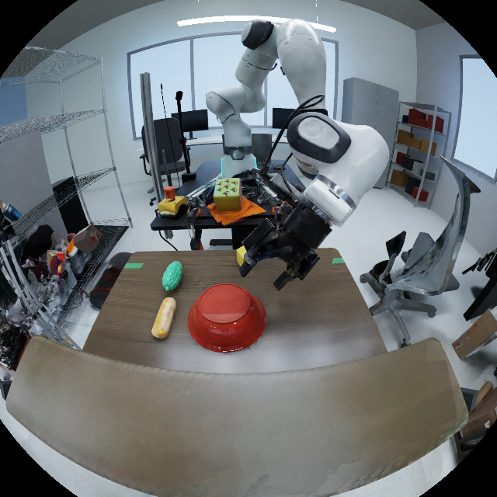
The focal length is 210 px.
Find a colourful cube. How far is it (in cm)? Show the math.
Pixel: (230, 195)
Edge pixels: (207, 194), (242, 194)
Span in pixels = 242 - 207 = 35 px
Physical span ≈ 10.8 cm
Distance = focal length · physical span / span in pixels = 210 · 10.8 / 35 = 64.8 cm
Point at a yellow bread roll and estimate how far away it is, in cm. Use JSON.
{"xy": [170, 305], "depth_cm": 39.8}
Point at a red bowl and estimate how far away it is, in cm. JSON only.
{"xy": [238, 314], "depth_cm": 34.9}
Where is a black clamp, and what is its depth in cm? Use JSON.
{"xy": [196, 244], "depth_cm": 63.4}
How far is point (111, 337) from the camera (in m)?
0.342
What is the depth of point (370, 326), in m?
0.364
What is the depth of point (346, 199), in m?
0.287
